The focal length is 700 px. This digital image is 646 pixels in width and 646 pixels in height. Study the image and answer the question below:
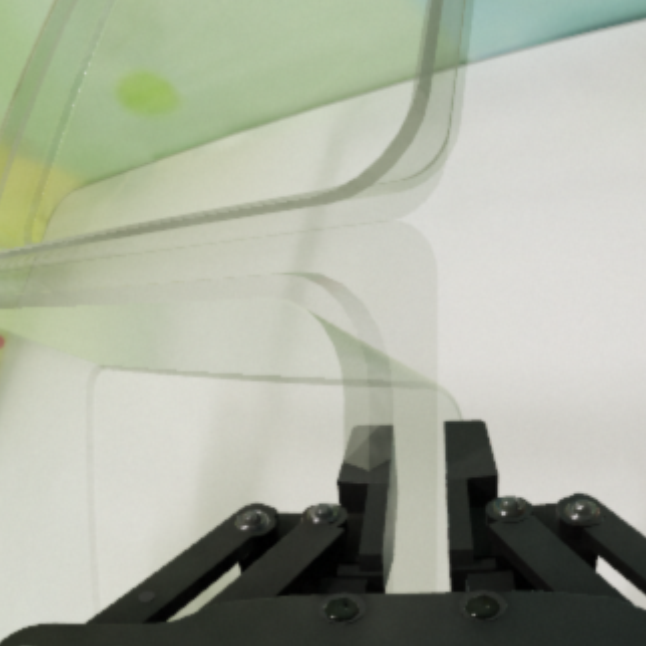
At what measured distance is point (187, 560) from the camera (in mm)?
90

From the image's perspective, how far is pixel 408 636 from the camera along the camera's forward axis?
0.068 m

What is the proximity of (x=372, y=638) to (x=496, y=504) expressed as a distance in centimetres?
3.4

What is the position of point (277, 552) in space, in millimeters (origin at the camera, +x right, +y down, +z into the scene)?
(-7, 31, 91)

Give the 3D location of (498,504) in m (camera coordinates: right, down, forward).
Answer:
(0.024, 0.026, 0.095)

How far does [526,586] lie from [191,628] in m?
0.047

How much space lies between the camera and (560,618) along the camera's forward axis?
6.7cm

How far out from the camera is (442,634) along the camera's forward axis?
6.7 centimetres

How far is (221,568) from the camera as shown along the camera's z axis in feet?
0.295

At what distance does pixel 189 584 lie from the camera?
0.085 meters

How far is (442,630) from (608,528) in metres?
0.032

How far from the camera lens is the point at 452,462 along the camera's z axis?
0.358ft

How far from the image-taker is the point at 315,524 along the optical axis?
9.7 cm

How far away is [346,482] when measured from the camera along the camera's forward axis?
0.353 ft

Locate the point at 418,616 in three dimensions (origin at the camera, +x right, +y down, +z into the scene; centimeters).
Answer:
(0.9, 3.2, 7.0)
